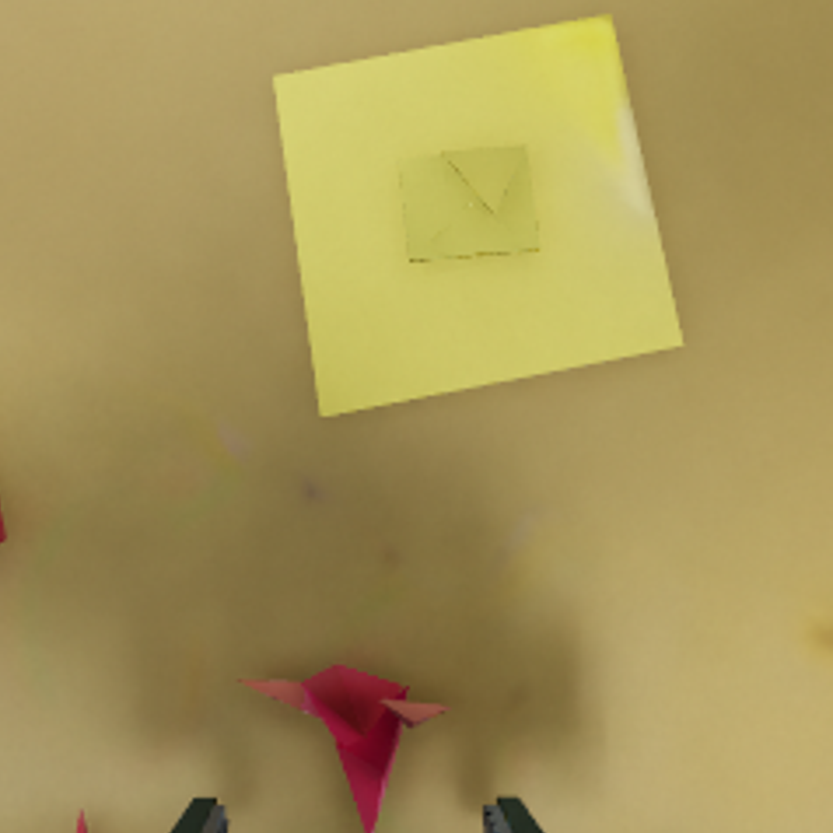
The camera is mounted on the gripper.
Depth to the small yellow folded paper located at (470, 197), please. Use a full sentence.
Relative to the camera, the small yellow folded paper located at (470, 197) sits at a depth of 17.3 centimetres.
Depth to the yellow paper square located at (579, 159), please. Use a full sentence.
Relative to the camera, the yellow paper square located at (579, 159) sits at a depth of 17.7 centimetres.
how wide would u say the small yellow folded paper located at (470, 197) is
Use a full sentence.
The estimated width of the small yellow folded paper located at (470, 197) is 3.6 centimetres.
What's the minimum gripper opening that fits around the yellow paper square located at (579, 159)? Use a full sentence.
The yellow paper square located at (579, 159) is approximately 10.0 centimetres in width.
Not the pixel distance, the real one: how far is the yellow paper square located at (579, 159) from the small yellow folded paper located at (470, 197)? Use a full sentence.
Going straight from the yellow paper square located at (579, 159) to the small yellow folded paper located at (470, 197) covers 3.4 centimetres.
